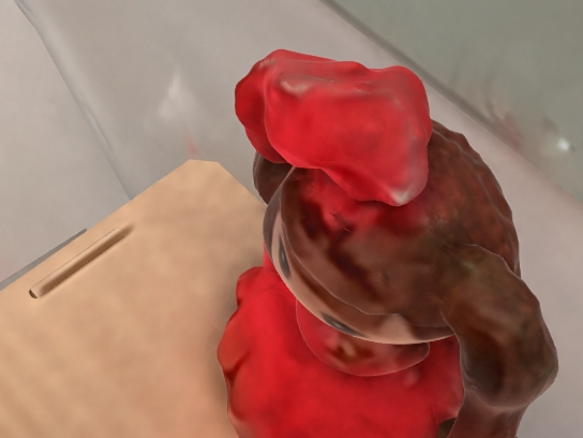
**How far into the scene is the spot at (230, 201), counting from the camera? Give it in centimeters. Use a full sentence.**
Along the camera's viewing axis, the spot at (230, 201) is 25.7 cm out.

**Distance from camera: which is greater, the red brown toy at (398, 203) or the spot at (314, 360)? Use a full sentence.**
Between the red brown toy at (398, 203) and the spot at (314, 360), the one lying at greater depth is the spot at (314, 360).

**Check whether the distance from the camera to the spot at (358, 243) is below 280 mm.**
Yes.

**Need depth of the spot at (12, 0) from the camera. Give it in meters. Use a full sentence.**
The camera sees the spot at (12, 0) at a depth of 0.721 m.

